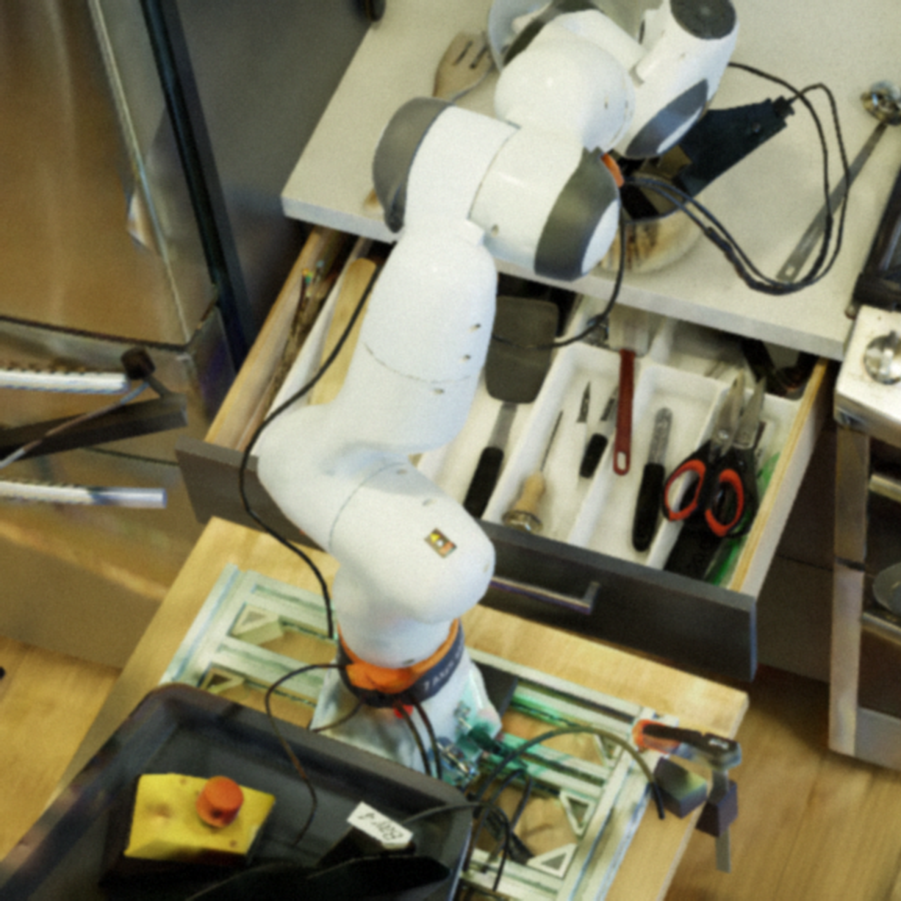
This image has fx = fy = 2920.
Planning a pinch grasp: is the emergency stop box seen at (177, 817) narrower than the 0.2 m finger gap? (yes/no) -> yes
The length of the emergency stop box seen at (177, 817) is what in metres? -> approx. 0.15 m
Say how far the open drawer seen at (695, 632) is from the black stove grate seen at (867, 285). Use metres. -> approx. 0.42 m
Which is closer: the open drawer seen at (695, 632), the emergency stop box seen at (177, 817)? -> the emergency stop box
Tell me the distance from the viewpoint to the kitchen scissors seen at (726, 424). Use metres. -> approx. 3.24 m
